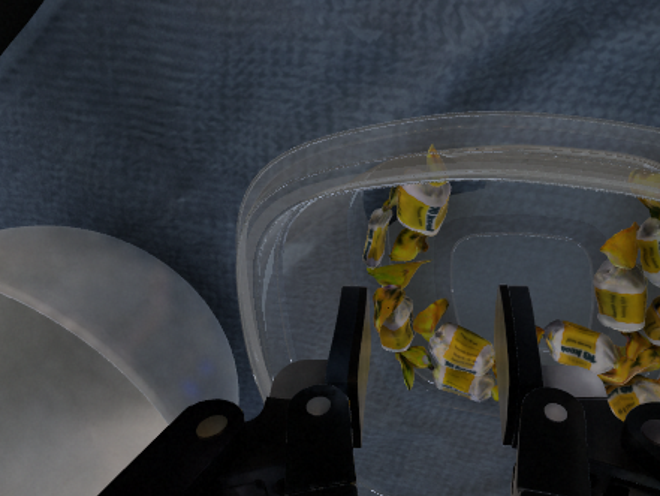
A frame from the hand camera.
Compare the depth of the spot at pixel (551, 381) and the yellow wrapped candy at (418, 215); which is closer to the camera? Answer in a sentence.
From the camera's viewpoint, the closer of the spot at pixel (551, 381) and the yellow wrapped candy at (418, 215) is the spot at pixel (551, 381).
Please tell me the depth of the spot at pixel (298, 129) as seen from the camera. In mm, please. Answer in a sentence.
In this image, the depth of the spot at pixel (298, 129) is roughly 239 millimeters.
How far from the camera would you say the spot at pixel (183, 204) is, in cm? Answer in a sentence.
Looking through the camera, the spot at pixel (183, 204) is about 27.8 centimeters away.
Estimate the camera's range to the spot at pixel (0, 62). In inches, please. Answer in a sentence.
The spot at pixel (0, 62) appears at a camera distance of 11.0 inches.
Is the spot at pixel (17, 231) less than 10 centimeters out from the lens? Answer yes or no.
no
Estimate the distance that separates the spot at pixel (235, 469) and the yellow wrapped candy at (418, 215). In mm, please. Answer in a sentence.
The spot at pixel (235, 469) and the yellow wrapped candy at (418, 215) sit about 123 millimeters from each other.
